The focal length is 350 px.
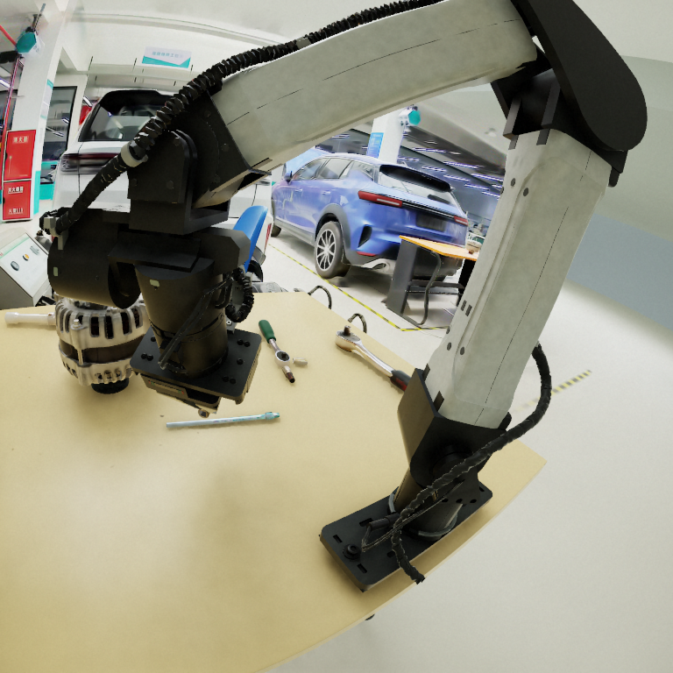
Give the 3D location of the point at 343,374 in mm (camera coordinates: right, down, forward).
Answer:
(11, 65, 589)

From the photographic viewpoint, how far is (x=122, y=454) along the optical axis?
31.8 centimetres

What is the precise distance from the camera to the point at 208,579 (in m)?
0.225

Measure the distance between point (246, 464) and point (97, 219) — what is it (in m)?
0.287

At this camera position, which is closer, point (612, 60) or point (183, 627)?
point (612, 60)

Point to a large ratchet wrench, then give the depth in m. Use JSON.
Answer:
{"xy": [349, 344], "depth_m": 0.656}

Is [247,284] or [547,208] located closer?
[547,208]

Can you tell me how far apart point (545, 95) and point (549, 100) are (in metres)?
0.012

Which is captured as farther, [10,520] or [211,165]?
[10,520]

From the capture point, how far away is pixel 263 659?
0.565 feet

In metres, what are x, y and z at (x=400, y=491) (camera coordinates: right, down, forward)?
(0.059, 0.141, 0.293)

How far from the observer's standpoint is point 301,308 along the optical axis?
32.96 inches

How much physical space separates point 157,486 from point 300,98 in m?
0.350

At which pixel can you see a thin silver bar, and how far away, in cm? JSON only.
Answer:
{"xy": [272, 415], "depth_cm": 43.6}

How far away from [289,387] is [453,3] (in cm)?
49.4

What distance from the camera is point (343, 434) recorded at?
444 mm

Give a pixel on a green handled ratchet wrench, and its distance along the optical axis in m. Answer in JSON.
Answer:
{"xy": [279, 355], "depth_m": 0.574}

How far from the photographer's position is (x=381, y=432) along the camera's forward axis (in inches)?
18.23

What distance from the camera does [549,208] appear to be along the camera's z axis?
168 millimetres

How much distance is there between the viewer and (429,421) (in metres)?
0.221
